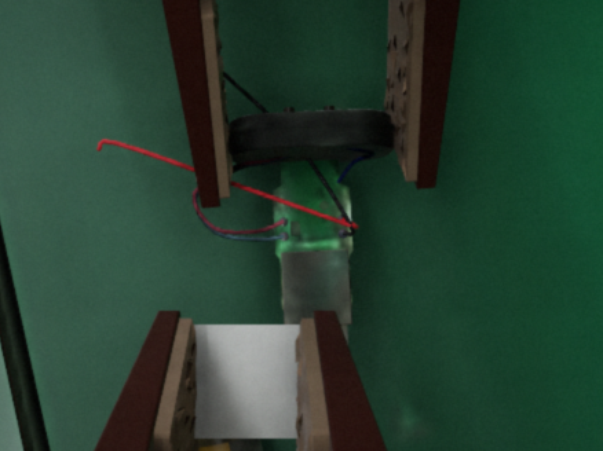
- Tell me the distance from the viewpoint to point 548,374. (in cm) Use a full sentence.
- Along the camera's viewing axis, point 548,374 is 23.1 centimeters out.
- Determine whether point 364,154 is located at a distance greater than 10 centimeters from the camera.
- yes
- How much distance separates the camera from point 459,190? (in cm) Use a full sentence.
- Measured from the camera, point 459,190 is 23.4 centimeters away.
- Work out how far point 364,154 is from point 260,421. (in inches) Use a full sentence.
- Point 364,154 and point 260,421 are 2.6 inches apart.
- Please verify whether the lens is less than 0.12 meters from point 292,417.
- no
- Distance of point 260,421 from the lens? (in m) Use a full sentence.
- The camera is separated from point 260,421 by 0.156 meters.
